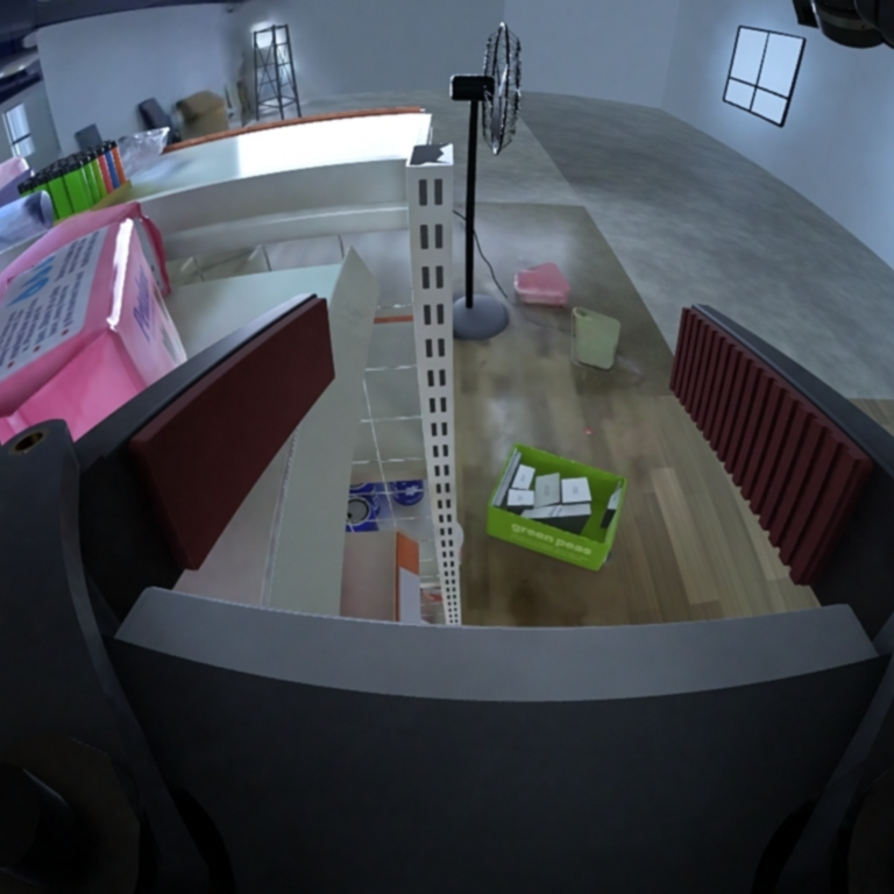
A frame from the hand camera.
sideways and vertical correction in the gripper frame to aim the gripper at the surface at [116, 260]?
Left 0.147 m; up 0.029 m.
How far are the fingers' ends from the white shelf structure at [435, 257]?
About 0.224 m.
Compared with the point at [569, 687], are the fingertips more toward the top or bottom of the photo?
Top.
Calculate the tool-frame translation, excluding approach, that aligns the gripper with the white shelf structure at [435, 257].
Left 0.049 m; down 0.013 m.
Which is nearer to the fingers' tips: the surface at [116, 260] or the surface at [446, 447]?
The surface at [116, 260].
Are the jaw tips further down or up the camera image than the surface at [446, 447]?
Up.
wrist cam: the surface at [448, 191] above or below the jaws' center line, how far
Up 0.034 m.
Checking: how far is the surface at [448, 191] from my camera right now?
About 0.278 m.
